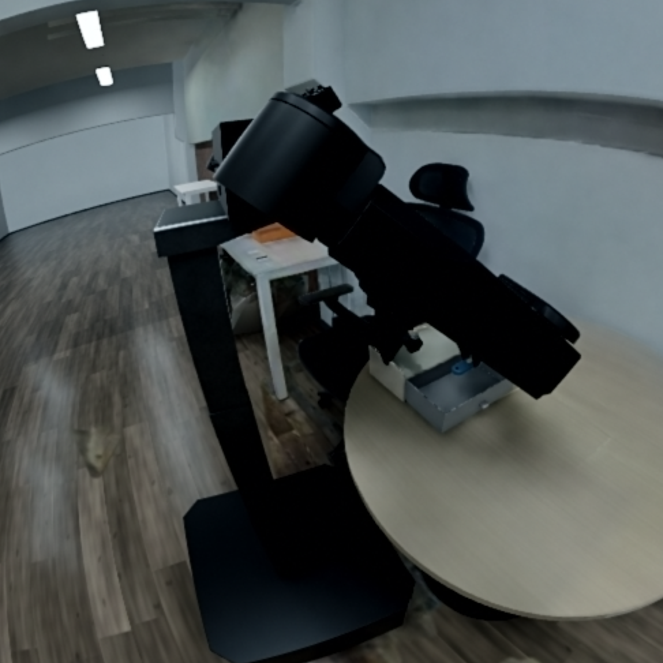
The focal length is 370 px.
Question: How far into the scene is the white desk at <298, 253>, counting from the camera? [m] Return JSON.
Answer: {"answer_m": 1.79}

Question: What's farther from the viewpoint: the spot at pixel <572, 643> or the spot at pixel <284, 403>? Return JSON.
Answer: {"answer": "spot at pixel <284, 403>"}

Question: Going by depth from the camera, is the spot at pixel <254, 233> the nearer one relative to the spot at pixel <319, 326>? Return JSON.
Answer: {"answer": true}

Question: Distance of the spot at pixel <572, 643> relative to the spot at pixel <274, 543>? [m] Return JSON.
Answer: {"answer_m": 1.02}

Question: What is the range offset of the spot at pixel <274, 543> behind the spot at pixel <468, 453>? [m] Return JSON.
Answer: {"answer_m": 0.14}

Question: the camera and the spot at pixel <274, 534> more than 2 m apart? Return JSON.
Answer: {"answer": false}

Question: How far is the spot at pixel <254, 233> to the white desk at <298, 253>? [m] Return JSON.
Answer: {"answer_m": 0.40}

